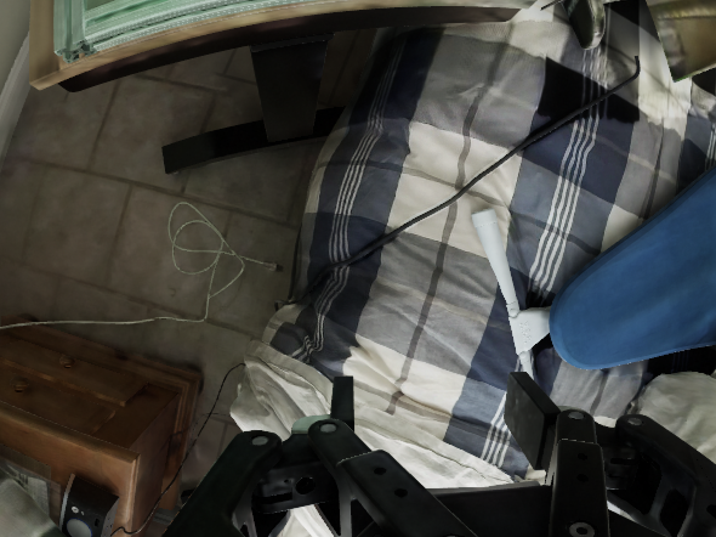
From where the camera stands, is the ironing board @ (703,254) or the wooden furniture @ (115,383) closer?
ironing board
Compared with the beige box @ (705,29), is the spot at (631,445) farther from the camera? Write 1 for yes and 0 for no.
0
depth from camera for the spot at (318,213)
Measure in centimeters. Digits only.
69.0
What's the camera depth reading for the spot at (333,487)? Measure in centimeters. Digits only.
11.4
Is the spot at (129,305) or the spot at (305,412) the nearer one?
spot at (305,412)
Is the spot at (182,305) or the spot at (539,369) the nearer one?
spot at (539,369)
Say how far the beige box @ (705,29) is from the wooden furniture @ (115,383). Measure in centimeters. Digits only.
135.8
